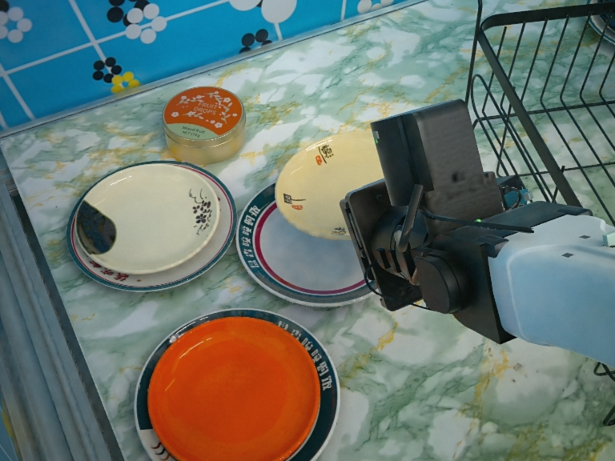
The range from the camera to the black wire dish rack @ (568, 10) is 0.759 metres.
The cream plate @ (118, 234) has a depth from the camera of 0.736 metres.
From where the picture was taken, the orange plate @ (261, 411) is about 0.611 metres away.
